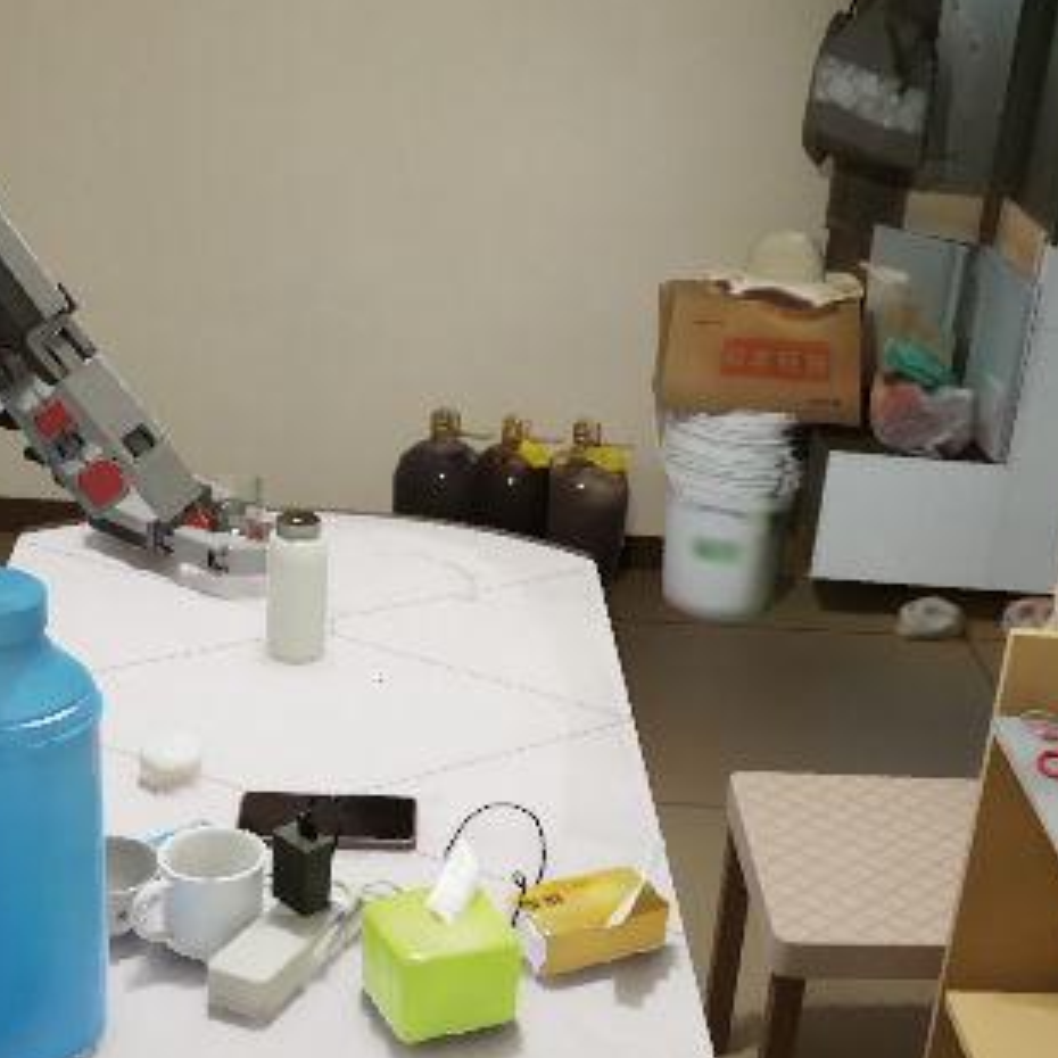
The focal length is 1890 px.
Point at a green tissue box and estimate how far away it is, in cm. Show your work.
Position in the image: (465, 953)
Opposite edges: (362, 969), (521, 954)
Size in pixels = sqrt((521 - 362)^2 + (969 - 954)^2) = 160 px
Actual size: about 13.7 cm
Distance from the camera = focal length * actual size / size in pixels = 1890 * 13.7 / 160 = 161.8 cm
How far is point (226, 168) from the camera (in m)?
3.863
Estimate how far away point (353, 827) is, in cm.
177.9
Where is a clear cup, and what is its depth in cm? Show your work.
Position in the image: (223, 513)
Opposite edges: (228, 474), (228, 541)
Size in pixels = 541 - 474 = 67 px
Actual size: about 7.9 cm
Distance from the camera = focal length * actual size / size in pixels = 1890 * 7.9 / 67 = 222.9 cm
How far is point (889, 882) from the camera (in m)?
2.396
